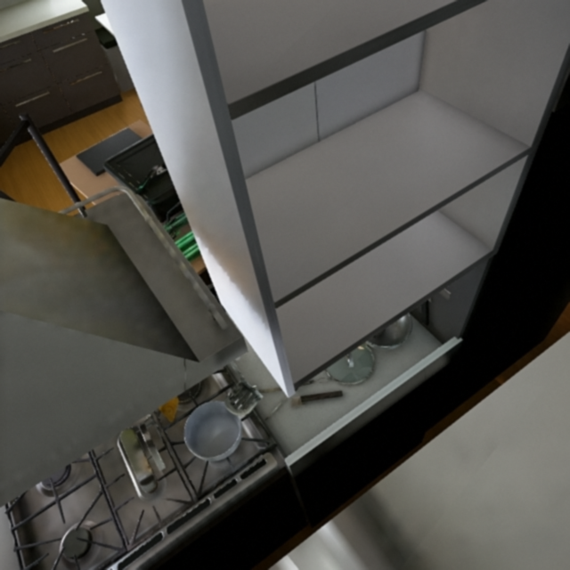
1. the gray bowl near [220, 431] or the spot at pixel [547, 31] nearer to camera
the spot at pixel [547, 31]
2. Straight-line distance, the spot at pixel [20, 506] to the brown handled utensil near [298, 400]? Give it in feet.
3 feet
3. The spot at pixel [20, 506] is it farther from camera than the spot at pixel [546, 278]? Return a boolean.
false
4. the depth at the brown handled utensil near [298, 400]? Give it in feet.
5 feet
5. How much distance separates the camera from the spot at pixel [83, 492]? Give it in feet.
5 feet
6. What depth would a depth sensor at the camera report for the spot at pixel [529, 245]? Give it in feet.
4 feet
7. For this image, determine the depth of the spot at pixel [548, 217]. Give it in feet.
4 feet
